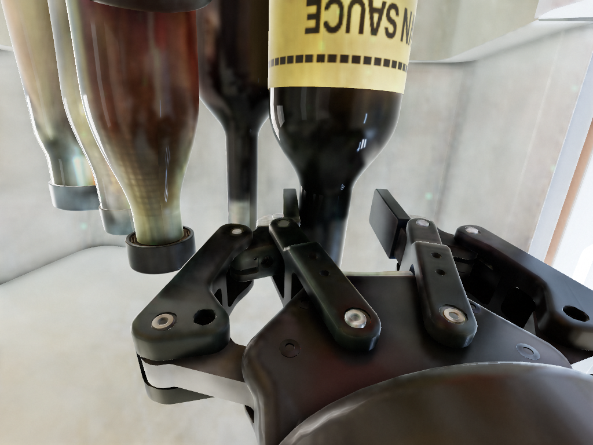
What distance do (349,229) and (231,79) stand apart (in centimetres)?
15.1

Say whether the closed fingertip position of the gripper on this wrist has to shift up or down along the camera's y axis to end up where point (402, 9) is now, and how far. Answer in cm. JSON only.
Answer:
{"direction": "up", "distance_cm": 7.2}

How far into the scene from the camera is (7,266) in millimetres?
251

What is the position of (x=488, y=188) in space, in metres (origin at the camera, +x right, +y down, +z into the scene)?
(0.107, -0.019, 0.172)

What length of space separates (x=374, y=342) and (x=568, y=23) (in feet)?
0.461

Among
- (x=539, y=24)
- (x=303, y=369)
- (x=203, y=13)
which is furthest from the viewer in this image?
(x=203, y=13)

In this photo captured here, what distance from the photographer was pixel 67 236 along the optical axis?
0.296 metres

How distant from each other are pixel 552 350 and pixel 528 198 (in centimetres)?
8.8

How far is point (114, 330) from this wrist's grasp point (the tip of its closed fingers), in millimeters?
164

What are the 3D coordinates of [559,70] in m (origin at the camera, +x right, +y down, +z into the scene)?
(0.108, -0.062, 0.127)

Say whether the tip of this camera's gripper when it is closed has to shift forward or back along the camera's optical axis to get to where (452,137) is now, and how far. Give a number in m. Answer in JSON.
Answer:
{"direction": "forward", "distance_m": 0.043}

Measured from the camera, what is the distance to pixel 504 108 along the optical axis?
162mm

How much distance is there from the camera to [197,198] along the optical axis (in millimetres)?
285

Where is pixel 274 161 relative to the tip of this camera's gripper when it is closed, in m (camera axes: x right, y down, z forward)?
(-0.039, -0.040, 0.084)

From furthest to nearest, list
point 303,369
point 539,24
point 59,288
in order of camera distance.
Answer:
point 59,288, point 539,24, point 303,369

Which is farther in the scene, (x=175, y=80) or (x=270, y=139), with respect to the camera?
(x=270, y=139)

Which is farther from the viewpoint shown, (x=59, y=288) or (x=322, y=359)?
(x=59, y=288)

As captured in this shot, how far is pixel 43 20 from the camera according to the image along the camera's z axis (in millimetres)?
181

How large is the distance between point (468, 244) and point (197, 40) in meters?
0.161

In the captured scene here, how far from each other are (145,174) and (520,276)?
163 mm

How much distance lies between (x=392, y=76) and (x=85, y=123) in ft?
0.543

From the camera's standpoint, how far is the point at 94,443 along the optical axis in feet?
0.441

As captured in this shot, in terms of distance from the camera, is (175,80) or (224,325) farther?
(175,80)

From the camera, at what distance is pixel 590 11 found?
10.6cm

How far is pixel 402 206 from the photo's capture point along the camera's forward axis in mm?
245

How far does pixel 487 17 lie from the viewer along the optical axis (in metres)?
0.151

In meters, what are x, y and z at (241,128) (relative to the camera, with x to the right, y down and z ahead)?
(-0.033, -0.056, 0.183)
